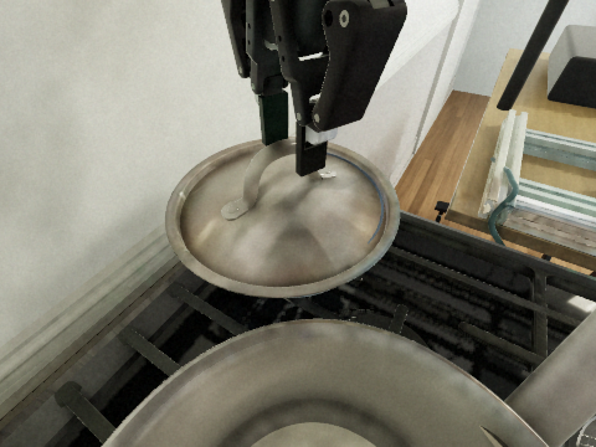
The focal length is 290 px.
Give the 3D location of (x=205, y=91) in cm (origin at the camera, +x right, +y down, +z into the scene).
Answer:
(-10.6, -15.2, 32.7)

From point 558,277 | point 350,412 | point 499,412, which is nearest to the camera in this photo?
point 499,412

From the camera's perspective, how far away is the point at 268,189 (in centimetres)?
23.9

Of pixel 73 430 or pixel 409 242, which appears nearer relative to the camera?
pixel 73 430

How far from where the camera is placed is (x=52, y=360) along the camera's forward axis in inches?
10.66

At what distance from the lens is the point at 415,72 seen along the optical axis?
4.094 feet

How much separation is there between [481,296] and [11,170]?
434 millimetres

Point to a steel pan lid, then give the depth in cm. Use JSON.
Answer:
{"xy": [255, 212], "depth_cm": 22.3}

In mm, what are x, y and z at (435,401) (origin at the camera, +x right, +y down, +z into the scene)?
(66, 86, 139)

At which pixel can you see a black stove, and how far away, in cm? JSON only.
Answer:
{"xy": [73, 397], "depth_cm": 20.3}

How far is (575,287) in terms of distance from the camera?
0.274m

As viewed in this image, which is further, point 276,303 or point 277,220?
point 276,303

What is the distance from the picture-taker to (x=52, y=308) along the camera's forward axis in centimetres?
26.7

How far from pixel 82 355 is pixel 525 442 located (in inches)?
14.69

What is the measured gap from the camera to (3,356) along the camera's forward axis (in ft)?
0.789

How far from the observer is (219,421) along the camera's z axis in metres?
0.161

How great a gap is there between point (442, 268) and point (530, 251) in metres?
1.641

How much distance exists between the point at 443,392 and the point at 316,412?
0.098 metres

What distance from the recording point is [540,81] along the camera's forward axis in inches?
35.56
